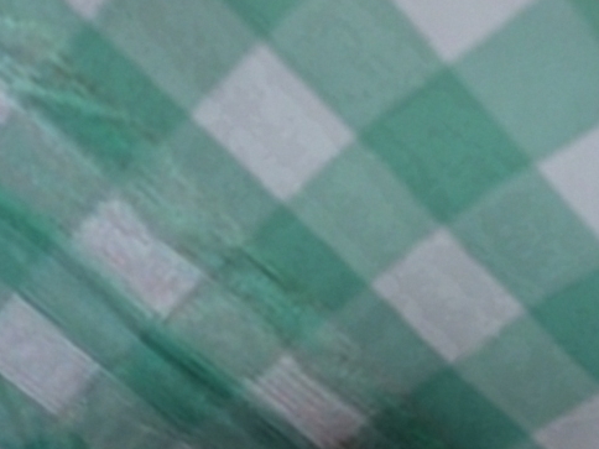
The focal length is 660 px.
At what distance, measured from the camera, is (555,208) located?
0.594 ft

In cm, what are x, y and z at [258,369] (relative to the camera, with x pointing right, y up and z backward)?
(-1.3, -4.6, -20.7)

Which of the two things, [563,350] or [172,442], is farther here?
[172,442]

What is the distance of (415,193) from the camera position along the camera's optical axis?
184mm

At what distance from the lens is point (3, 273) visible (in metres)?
0.208

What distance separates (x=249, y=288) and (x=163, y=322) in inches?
1.16

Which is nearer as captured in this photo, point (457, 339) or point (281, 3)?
point (281, 3)

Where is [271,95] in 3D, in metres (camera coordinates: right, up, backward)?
(-0.007, 0.034, -0.180)

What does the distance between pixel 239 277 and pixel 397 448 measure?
7.9cm

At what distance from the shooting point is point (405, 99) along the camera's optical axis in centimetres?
17.6

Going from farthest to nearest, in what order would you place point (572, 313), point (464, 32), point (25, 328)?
1. point (25, 328)
2. point (572, 313)
3. point (464, 32)

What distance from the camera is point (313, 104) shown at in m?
0.179

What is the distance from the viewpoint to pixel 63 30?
179 mm

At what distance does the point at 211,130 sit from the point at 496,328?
0.102m

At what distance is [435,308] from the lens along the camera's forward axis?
0.195m

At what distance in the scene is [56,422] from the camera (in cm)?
22.5

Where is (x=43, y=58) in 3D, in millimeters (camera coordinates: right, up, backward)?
(-69, 45, -182)

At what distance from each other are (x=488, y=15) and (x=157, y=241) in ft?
0.357

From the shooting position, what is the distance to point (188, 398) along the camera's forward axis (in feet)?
0.694

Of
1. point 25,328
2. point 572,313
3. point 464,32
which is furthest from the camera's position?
point 25,328

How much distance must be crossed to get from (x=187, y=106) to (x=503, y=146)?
8.6 cm

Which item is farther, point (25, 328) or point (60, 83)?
point (25, 328)

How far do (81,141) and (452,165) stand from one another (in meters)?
0.105
